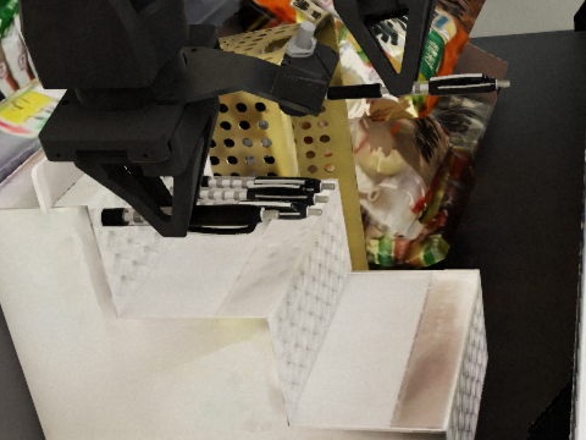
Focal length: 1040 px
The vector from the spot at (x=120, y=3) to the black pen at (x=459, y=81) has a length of 34 centimeters.
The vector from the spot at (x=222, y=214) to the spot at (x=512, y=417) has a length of 41 centimeters.
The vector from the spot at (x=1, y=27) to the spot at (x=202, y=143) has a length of 58 centimeters.
